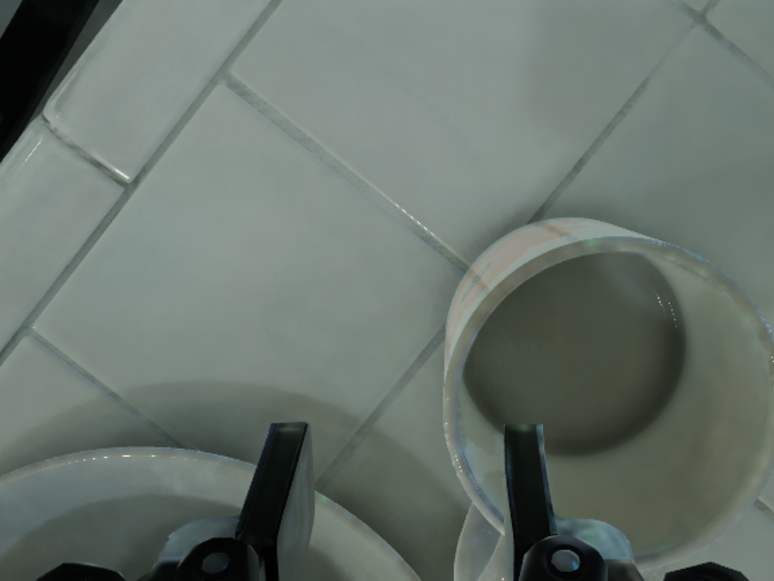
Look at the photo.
- wrist camera: gripper needs up or down to point at point (84, 561)?
- Go down to aim at point (84, 561).
- Do we move right or left to line up with point (559, 360)?
- Going by the photo, right.
- Check whether point (84, 561) lies right of the TCP. (yes/no)
- No.
- Is point (576, 276) inside 96 mm of the manipulator's finger tips? (yes/no)
- No.
- How much does the wrist need to advance for the fingertips to be even with point (559, 360)?
- Roughly 132 mm ahead of the tips.
- Still short of point (84, 561) after the jaws advance 80 mm straight ahead? (yes/no)
- Yes.
